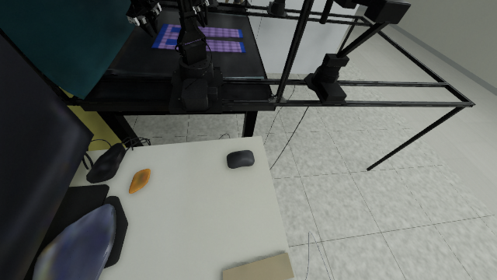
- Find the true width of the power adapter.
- 6.0 cm
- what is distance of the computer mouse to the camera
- 52.6 cm
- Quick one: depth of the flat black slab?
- 43.3 cm
